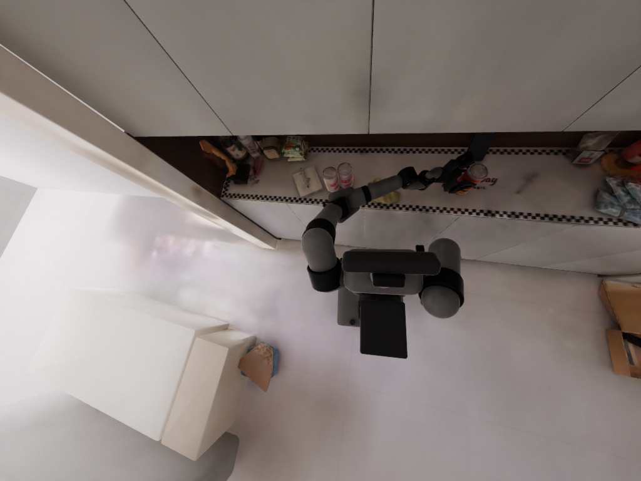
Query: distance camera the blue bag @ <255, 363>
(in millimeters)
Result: 1508mm
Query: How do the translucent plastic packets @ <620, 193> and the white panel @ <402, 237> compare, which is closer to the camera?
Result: the translucent plastic packets
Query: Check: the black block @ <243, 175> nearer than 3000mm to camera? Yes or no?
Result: yes
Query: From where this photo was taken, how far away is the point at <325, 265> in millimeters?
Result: 521mm
